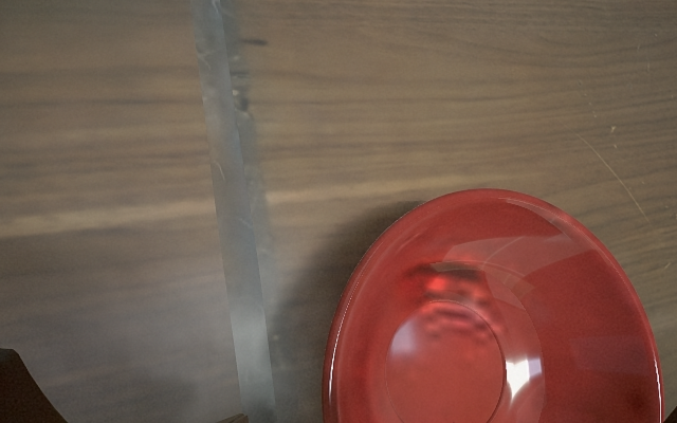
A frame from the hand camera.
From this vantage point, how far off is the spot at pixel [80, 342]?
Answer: The spot at pixel [80, 342] sits about 7.8 inches away.
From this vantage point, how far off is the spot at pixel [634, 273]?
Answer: The spot at pixel [634, 273] sits about 11.9 inches away.
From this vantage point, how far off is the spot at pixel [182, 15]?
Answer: The spot at pixel [182, 15] sits about 9.4 inches away.
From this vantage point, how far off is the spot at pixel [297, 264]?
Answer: The spot at pixel [297, 264] sits about 9.2 inches away.
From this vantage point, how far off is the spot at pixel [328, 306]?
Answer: The spot at pixel [328, 306] sits about 9.2 inches away.
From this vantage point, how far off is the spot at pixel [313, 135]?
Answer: The spot at pixel [313, 135] sits about 9.8 inches away.
